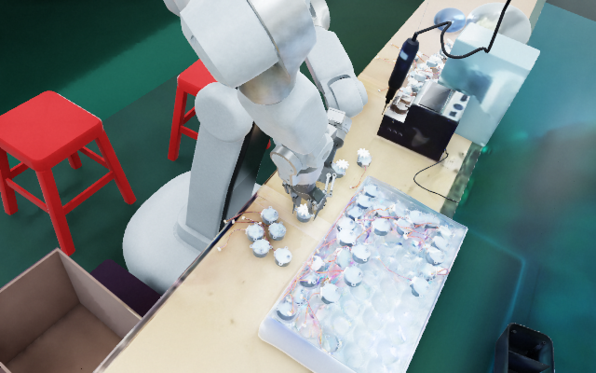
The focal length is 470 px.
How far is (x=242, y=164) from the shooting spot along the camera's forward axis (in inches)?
48.13

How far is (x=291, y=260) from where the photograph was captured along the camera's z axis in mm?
1007

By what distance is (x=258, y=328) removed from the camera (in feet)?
2.982

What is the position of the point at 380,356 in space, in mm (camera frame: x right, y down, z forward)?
(149, 307, 842)

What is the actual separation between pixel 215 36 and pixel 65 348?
1059 millimetres

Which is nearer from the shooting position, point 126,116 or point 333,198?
point 333,198

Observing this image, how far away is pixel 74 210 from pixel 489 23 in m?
1.781

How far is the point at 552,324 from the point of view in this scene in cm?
101.0

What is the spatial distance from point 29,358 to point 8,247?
78.2cm

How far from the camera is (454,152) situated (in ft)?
4.385

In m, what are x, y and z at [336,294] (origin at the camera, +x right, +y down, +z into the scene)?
(0.074, 0.206, 0.891)

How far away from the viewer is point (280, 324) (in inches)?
32.82

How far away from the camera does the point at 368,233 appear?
1.021 m

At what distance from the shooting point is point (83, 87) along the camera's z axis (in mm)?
2413

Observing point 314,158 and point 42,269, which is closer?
point 314,158

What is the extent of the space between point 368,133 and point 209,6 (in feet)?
3.152

